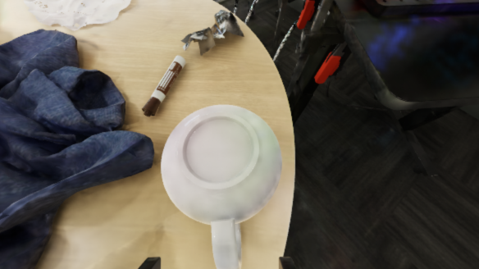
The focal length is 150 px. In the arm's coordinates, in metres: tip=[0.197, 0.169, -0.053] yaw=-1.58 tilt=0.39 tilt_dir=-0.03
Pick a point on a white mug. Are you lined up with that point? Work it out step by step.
White mug: at (239, 160)
Going straight down, the gripper lands at: (223, 258)
Gap right in the picture ≈ 0.009 m
Gap up in the picture ≈ 0.066 m
Picture right, in the arm's axes = (cos(yaw), sin(yaw)) = (cos(-1.58), sin(-1.58)) = (-0.009, -1.000)
Picture up, in the arm's axes = (-sin(yaw), cos(yaw)) = (1.000, -0.009)
Move = gap right × picture right + gap up × picture up = 0.009 × (-0.009, -1.000) + 0.066 × (1.000, -0.009) = (0.066, -0.010) m
Target = tip + move = (0.197, 0.169) + (0.066, -0.010) = (0.263, 0.159) m
Distance to move = √(0.066² + (-0.010)²) = 0.067 m
Lined up (within 0.02 m)? 0.067 ≥ 0.02, so no
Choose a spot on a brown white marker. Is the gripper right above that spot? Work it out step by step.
Brown white marker: at (176, 62)
Going straight down, the gripper lands at: (223, 258)
Gap right in the picture ≈ -0.099 m
Gap up in the picture ≈ 0.254 m
Picture right, in the arm's axes = (cos(yaw), sin(yaw)) = (cos(-1.58), sin(-1.58)) = (-0.009, -1.000)
Picture up, in the arm's axes = (-sin(yaw), cos(yaw)) = (1.000, -0.009)
Move = gap right × picture right + gap up × picture up = -0.099 × (-0.009, -1.000) + 0.254 × (1.000, -0.009) = (0.255, 0.097) m
Target = tip + move = (0.197, 0.169) + (0.255, 0.097) = (0.452, 0.266) m
Distance to move = √(0.255² + 0.097²) = 0.273 m
Lined up (within 0.02 m)? 0.273 ≥ 0.02, so no
